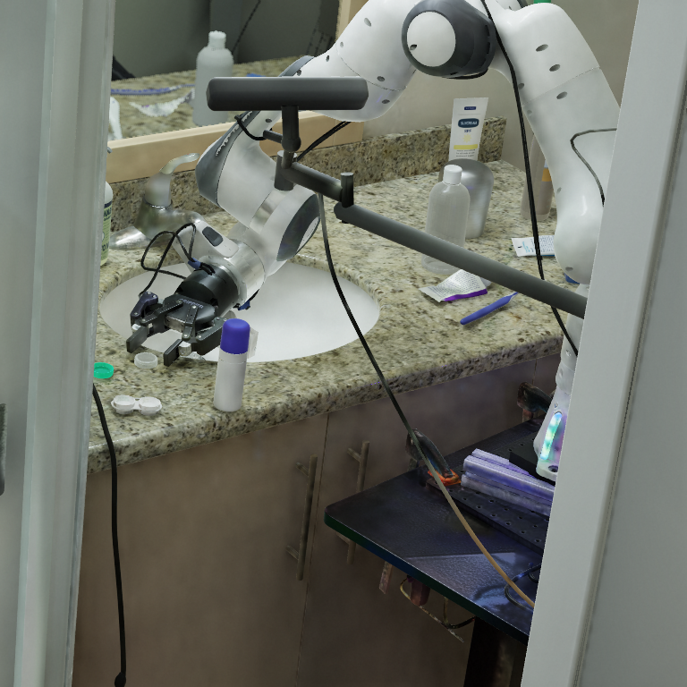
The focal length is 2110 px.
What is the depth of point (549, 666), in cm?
166.2
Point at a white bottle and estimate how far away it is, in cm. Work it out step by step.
Location: (224, 395)
Endpoints: (215, 378), (244, 382)
Apparent span = √((244 - 215)² + (382 - 378)²) = 29 px
Real span ≈ 3.7 cm
Depth = focal length × real span / apparent span = 2110 × 3.7 / 29 = 269.2 cm
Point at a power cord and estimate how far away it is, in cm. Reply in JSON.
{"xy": [114, 481], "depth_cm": 259.3}
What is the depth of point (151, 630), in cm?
282.9
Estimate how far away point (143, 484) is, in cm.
270.7
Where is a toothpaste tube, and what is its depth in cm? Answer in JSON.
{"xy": [462, 285], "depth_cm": 310.8}
